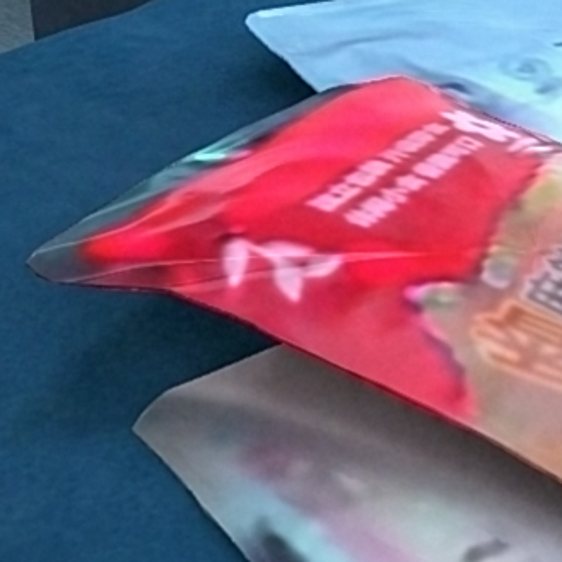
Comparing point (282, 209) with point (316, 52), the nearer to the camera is point (282, 209).
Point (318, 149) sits 26.3 centimetres from the camera.
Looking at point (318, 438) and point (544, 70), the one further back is point (544, 70).
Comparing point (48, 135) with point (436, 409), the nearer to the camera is point (436, 409).
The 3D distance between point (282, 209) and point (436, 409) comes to 6.4 centimetres.
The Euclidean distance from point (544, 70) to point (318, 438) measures 17.6 centimetres.
